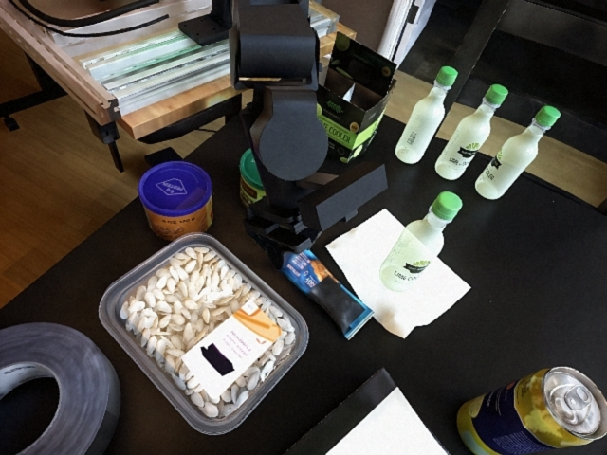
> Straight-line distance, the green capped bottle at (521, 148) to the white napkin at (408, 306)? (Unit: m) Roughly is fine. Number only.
0.29
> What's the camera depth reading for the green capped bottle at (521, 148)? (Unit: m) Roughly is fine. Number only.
0.55
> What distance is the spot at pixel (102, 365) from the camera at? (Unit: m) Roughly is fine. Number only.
0.35
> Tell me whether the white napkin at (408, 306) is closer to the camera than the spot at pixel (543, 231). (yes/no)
Yes
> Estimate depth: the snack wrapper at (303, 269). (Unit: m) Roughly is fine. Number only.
0.48
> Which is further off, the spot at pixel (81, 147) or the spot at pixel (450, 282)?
spot at pixel (81, 147)
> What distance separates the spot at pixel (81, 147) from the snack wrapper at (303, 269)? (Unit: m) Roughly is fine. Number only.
1.43
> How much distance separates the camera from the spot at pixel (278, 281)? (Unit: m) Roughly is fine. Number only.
0.48
